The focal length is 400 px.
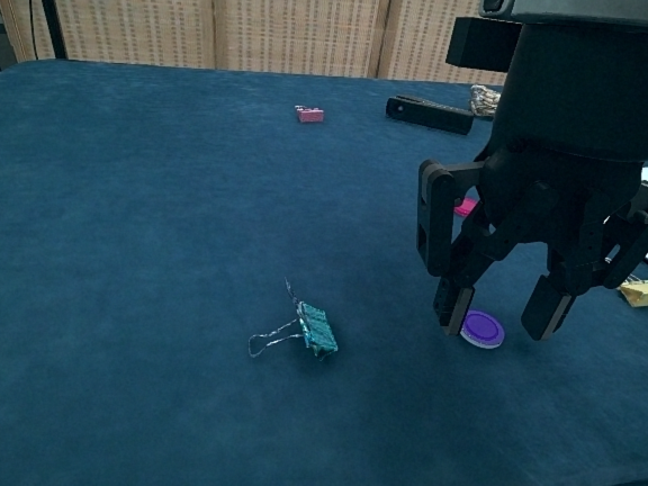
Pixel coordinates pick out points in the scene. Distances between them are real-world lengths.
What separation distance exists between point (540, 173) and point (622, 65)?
0.182 ft

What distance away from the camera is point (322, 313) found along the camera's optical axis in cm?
25.3

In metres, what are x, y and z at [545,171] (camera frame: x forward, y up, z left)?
(0.193, 0.035, -0.109)

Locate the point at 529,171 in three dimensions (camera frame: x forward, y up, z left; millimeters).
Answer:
(193, 35, -101)

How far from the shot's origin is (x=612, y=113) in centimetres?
15.6

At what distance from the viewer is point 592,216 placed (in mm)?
197

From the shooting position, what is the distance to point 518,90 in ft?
0.59

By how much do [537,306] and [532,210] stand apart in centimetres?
8.7

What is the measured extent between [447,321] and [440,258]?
0.166ft

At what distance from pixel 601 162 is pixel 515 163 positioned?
4.2 centimetres

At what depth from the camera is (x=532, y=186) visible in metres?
0.20

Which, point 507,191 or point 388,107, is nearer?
point 507,191

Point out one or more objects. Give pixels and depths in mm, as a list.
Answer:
- purple magnet (487, 330): 263 mm
- yellow binder clip (638, 296): 317 mm
- teal binder clip (325, 347): 238 mm
- black stapler (443, 122): 567 mm

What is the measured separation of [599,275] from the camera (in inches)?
9.07

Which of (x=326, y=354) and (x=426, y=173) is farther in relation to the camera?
(x=326, y=354)

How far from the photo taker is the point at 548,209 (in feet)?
0.64

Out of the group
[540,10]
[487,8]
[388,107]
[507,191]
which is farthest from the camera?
[388,107]

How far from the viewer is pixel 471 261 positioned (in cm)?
21.6
